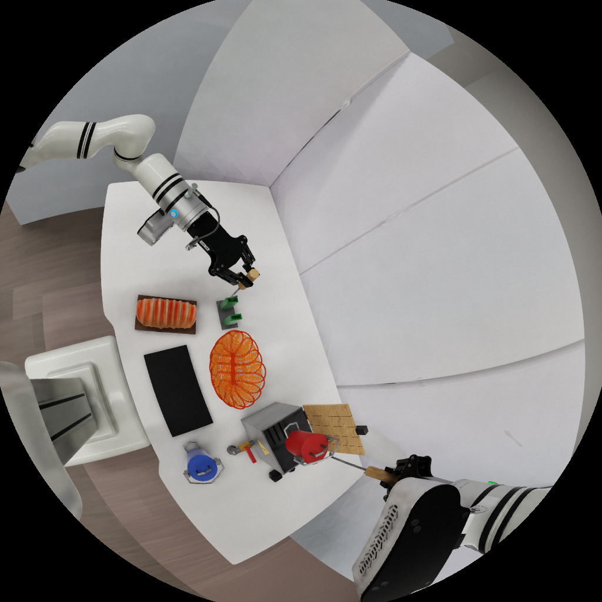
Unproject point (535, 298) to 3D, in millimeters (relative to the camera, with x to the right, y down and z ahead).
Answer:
(442, -5, 233)

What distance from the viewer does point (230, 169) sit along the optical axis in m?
0.644

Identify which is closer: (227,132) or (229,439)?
(229,439)

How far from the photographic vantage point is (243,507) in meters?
0.372

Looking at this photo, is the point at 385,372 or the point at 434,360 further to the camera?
the point at 385,372

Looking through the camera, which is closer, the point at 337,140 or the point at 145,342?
the point at 145,342

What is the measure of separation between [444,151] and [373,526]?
1.050 meters

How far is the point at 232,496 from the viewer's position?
0.372 meters

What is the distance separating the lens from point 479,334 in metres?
0.336

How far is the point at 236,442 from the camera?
43.9 cm

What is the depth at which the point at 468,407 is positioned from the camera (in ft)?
1.164

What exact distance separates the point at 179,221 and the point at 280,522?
0.801m

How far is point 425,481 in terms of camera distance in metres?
0.079

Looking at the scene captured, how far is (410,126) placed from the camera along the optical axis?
344mm

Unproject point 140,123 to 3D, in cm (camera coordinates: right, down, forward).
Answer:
(-22.8, -25.4, 17.0)

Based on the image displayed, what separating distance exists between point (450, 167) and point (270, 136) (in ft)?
1.745

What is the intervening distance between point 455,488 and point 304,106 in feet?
2.564
